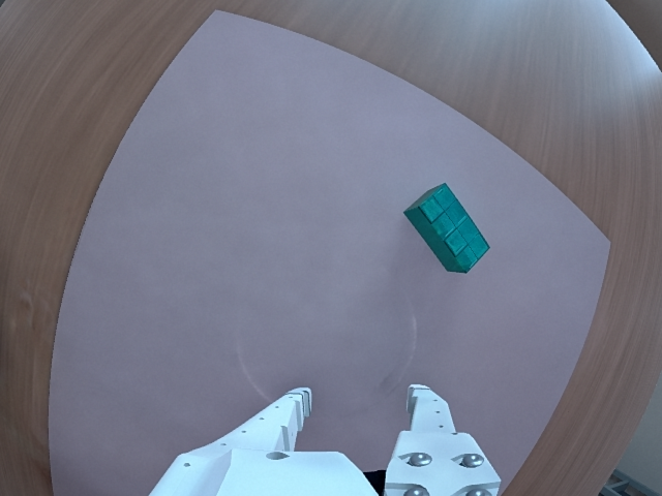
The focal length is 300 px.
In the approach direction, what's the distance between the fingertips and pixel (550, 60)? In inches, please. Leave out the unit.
2

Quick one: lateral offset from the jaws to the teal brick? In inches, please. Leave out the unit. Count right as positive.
+2

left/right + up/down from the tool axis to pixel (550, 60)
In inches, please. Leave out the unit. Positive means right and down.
+7, -9

